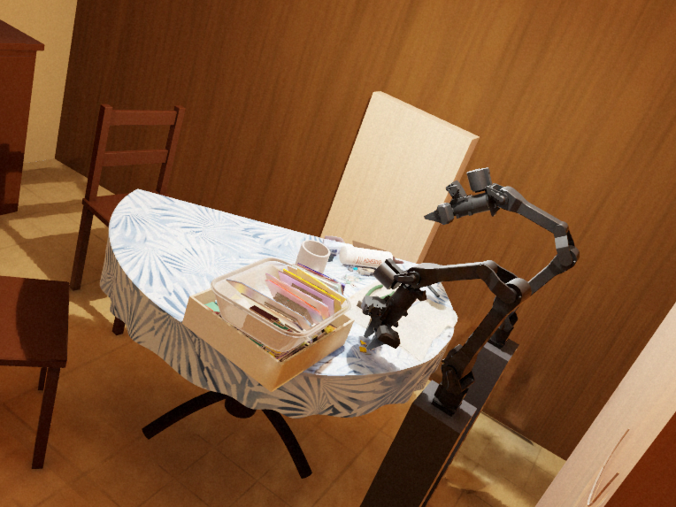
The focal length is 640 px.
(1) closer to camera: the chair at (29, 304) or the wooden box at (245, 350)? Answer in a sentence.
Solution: Of the chair at (29, 304) and the wooden box at (245, 350), the lower depth value goes to the wooden box.
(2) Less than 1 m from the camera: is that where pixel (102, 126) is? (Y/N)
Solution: N
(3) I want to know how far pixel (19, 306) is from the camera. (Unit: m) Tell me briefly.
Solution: Pixel (19, 306) lies at roughly 1.94 m from the camera.
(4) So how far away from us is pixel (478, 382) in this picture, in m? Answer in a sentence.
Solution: From where the picture was taken, pixel (478, 382) is about 2.05 m away.
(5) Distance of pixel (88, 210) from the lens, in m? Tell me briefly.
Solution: From the lens, pixel (88, 210) is about 2.64 m away.
